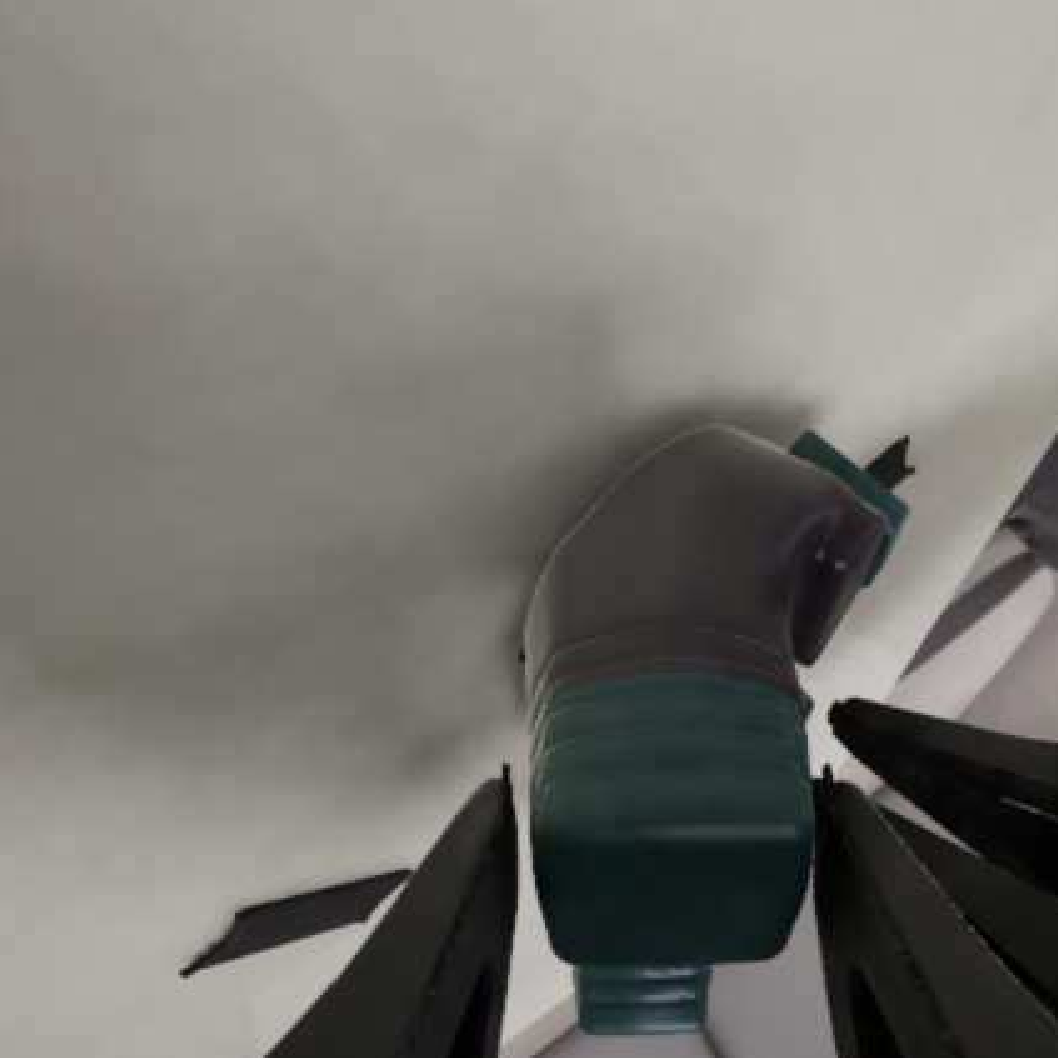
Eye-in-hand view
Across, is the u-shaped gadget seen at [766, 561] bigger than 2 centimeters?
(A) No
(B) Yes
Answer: B
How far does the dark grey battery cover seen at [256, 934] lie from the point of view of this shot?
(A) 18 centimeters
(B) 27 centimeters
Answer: A
